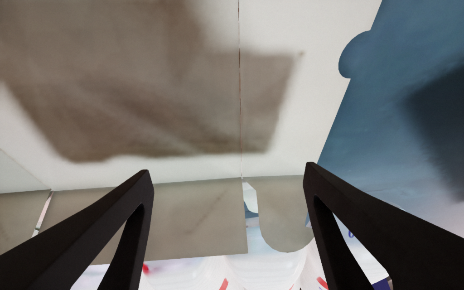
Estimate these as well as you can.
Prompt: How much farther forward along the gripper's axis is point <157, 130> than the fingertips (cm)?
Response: 3.3cm or so.

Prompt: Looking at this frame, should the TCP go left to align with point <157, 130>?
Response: Yes

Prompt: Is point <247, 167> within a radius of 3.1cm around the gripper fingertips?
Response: No

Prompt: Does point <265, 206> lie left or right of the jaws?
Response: Confirmed: right.

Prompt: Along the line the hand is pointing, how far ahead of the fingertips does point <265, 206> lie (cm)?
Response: Approximately 2.7cm.

